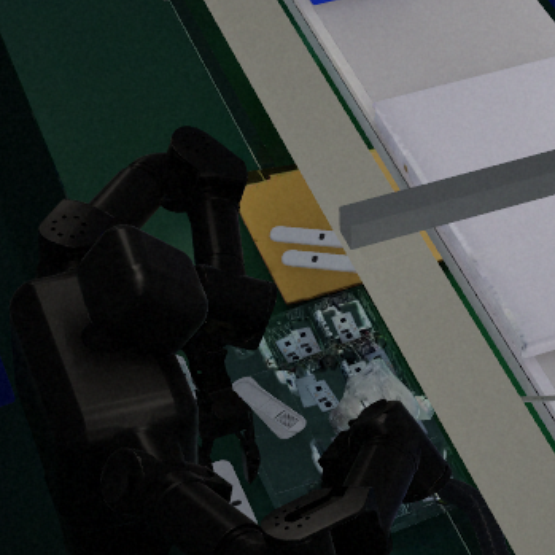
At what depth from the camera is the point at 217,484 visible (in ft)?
7.63

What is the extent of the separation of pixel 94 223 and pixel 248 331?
305mm

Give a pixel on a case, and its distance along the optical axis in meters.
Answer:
[290, 422], 2.933 meters

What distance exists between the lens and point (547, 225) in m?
2.51

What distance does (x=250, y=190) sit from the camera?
11.055 ft

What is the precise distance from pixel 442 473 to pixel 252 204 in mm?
1130

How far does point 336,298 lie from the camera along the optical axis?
312.8cm

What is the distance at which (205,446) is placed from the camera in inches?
109.96

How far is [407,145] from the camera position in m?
2.65

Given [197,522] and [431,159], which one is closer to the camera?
[197,522]

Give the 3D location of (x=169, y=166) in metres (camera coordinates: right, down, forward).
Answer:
(-0.169, -0.174, 2.834)

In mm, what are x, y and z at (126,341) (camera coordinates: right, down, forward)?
(-200, 84, 2388)

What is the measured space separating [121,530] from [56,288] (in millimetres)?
357

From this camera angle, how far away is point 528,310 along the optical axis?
2.39 metres

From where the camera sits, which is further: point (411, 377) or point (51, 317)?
point (411, 377)

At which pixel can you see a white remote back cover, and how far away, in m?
[322,239], 3.257 m

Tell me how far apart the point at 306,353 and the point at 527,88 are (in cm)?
62.4

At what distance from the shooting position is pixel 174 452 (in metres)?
2.35

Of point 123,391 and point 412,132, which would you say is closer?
point 123,391
